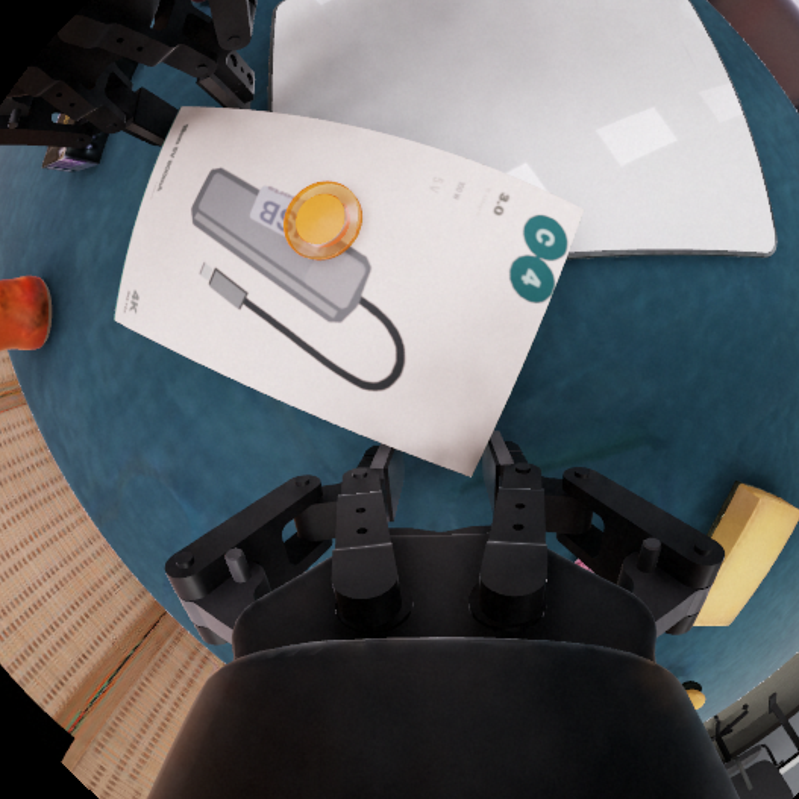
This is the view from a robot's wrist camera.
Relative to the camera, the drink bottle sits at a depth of 16.0 centimeters.
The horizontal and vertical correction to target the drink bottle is 33.4 centimeters left and 7.2 centimeters up.
